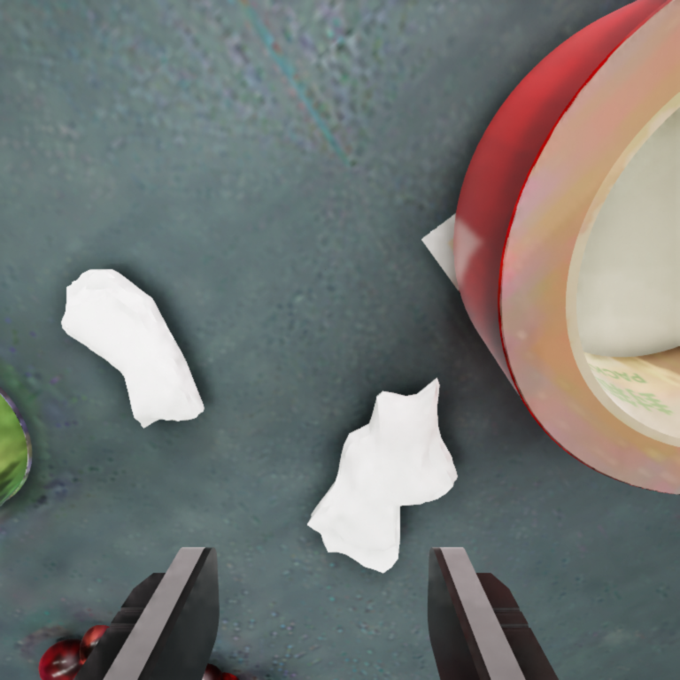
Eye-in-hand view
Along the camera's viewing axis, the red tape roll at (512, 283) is 9 centimeters out.
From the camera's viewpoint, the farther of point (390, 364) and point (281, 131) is point (390, 364).
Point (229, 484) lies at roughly 17 centimeters from the camera.
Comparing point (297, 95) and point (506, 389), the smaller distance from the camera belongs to point (297, 95).
